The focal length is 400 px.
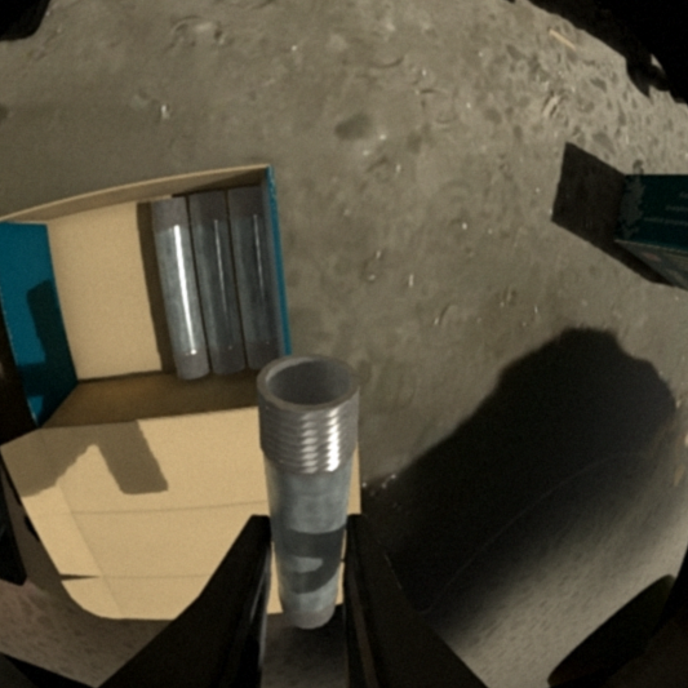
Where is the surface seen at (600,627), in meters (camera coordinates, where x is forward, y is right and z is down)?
(0.552, 0.549, 0.580)

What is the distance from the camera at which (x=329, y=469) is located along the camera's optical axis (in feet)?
0.234

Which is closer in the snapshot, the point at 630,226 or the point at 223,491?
the point at 223,491

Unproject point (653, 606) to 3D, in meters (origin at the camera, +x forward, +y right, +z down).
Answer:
(0.513, 0.655, 0.530)

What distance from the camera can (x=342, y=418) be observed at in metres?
0.068

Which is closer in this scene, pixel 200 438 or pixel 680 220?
pixel 200 438

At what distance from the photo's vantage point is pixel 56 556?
17.0cm

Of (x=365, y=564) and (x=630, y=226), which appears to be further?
(x=630, y=226)

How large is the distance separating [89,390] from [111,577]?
121 millimetres

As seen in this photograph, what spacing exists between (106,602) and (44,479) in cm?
10.2

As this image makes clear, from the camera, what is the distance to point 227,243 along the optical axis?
197mm

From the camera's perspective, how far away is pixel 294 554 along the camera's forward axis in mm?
86

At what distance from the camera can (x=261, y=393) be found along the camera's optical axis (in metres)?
0.067

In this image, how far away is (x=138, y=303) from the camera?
0.682ft

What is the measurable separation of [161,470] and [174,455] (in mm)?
12

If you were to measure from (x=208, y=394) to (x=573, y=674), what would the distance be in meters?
0.934

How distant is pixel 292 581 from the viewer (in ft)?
0.308
